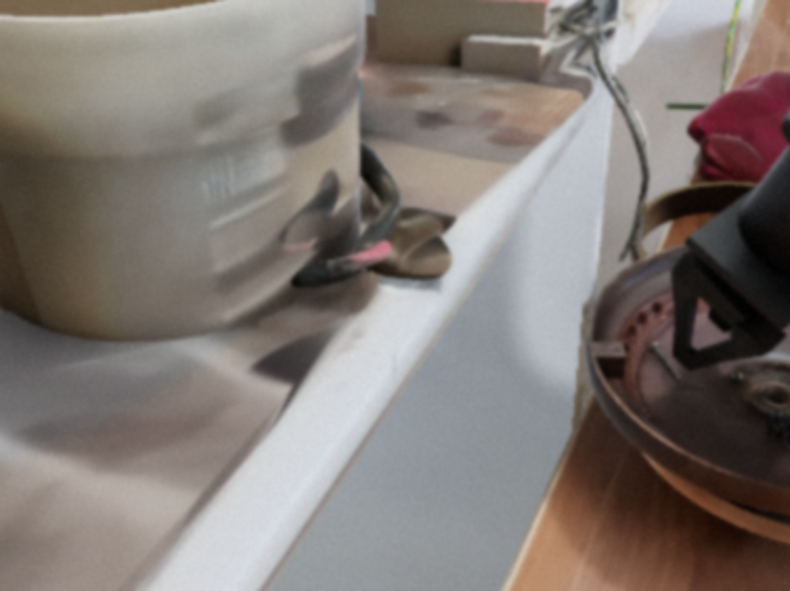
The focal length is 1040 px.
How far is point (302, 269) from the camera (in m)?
0.364
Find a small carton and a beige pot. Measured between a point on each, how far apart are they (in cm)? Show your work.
Small carton: at (472, 13), depth ≈ 53.0 cm
Beige pot: at (158, 164), depth ≈ 31.2 cm
Gap across the image ≈ 14.3 cm
Depth gap = 53.0 − 31.2 = 21.8 cm
Straight-line distance = √(gap across the image² + depth gap²) = √(14.3² + 21.8²) = 26.1 cm
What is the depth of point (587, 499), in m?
0.613
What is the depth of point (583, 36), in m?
0.552
